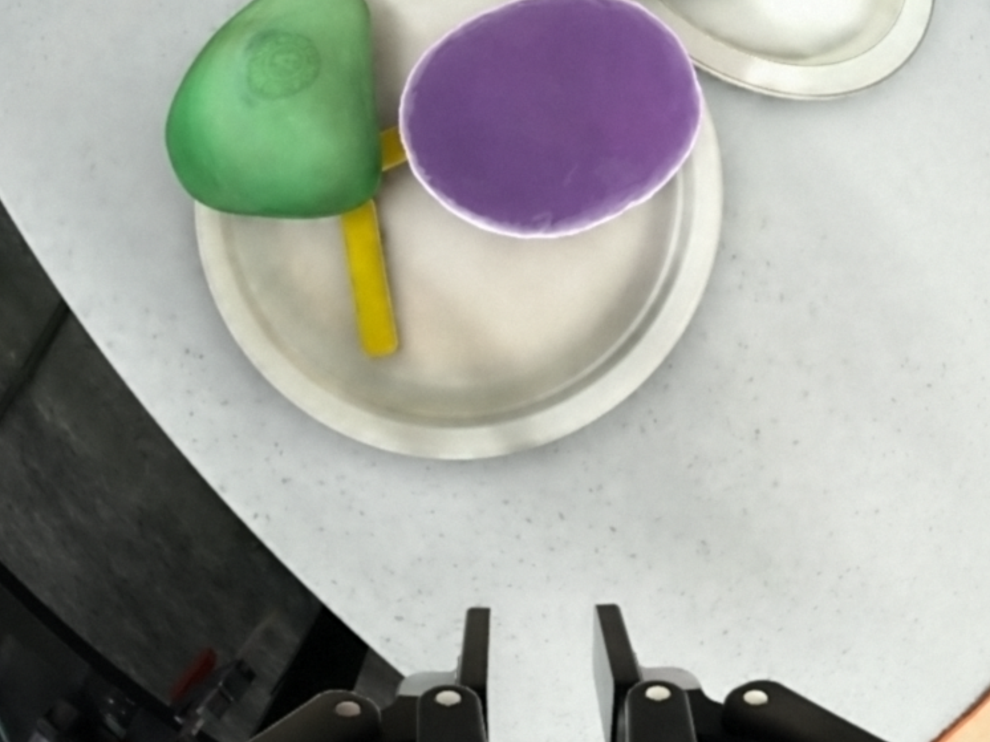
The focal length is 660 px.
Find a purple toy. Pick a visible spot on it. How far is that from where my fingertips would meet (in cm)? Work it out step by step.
Where the fingertips would meet: pixel (543, 640), depth ≈ 15.4 cm
Purple toy: pixel (573, 89), depth ≈ 15.9 cm
Forward = object depth − fingertip depth = 15.9 − 15.4 = 0.5 cm
Right of the fingertips ≈ 0.8 cm
Down from the fingertips ≈ -14.1 cm
Distance = √(forward² + right² + down²) = √(0.5² + 0.8² + (-14.1)²) = 14.1 cm
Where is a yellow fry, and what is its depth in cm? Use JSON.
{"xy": [376, 315], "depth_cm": 20.9}
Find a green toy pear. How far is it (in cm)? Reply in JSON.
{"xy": [232, 117], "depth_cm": 14.9}
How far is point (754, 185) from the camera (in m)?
0.227
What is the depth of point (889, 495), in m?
0.230
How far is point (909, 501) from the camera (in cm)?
23.1
